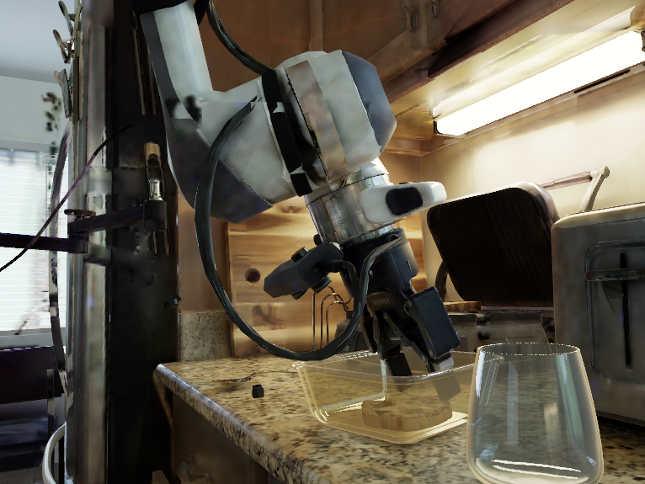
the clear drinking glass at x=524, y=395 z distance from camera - 0.303 m
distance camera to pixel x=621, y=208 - 0.424 m
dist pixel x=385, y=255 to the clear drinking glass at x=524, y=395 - 0.205 m
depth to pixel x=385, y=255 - 0.481 m
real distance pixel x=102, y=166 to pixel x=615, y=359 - 0.947 m
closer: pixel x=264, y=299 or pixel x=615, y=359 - pixel x=615, y=359
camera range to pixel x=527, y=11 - 0.651 m
